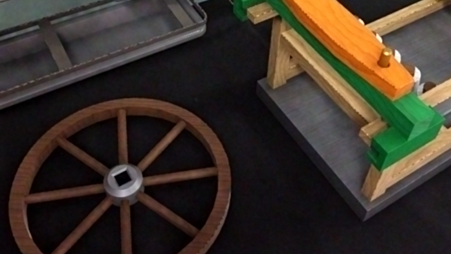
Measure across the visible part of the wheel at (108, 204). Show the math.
Real size ≈ 13.4 cm
Endpoints: (19, 249), (223, 147)
Apparent size = √((223 - 19)² + (249 - 147)²) = 228 px
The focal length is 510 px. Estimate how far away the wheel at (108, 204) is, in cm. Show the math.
Depth = focal length × real size / apparent size = 510 × 13.4 / 228 = 30.0 cm
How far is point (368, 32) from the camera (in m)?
0.268
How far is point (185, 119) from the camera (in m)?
0.360
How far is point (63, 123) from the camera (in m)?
0.352
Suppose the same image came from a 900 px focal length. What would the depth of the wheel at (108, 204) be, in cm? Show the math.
Depth = focal length × real size / apparent size = 900 × 13.4 / 228 = 52.9 cm
